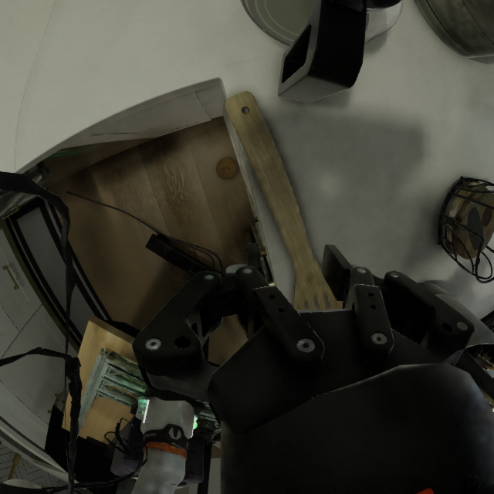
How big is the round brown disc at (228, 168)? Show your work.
Actual size: about 9.6 cm
Edge pixels: (216, 168), (237, 168)
Size in the image = 237 - 216 = 21 px
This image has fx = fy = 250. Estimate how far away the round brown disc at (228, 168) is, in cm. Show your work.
Depth = focal length * actual size / size in the image = 250 * 9.6 / 21 = 114.3 cm
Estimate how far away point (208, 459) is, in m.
0.67
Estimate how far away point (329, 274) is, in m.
0.15
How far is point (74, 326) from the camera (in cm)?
140.6
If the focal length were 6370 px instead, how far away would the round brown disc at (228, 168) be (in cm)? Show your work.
Depth = focal length * actual size / size in the image = 6370 * 9.6 / 21 = 2912.0 cm
